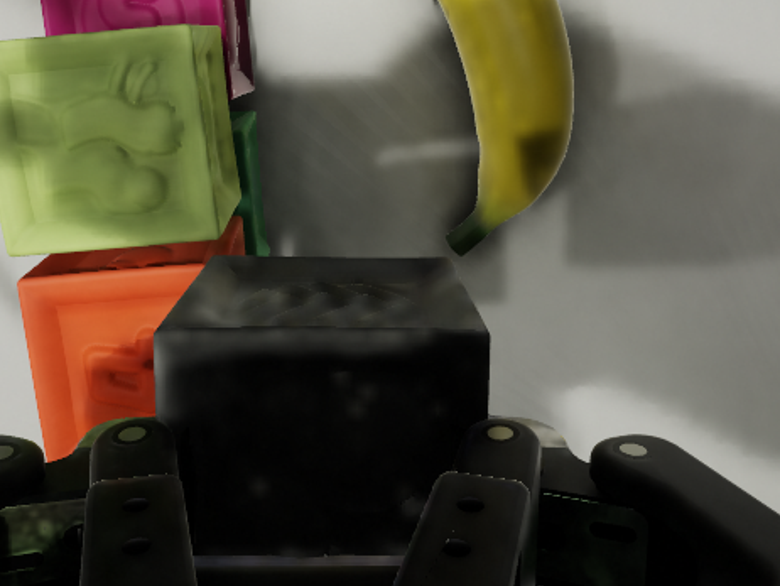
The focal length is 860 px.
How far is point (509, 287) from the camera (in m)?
0.331
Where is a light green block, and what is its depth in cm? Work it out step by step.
Location: (127, 168)
Opposite edges: (96, 32), (115, 247)
Size in pixels = √((115 - 96)² + (247 - 32)²) = 216 px
Actual size ≈ 5.3 cm
Depth = focal length × actual size / size in pixels = 860 × 5.3 / 216 = 21.1 cm
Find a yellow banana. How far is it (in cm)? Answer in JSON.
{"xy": [500, 59], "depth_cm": 28.1}
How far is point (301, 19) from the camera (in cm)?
31.1
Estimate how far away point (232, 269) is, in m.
0.186
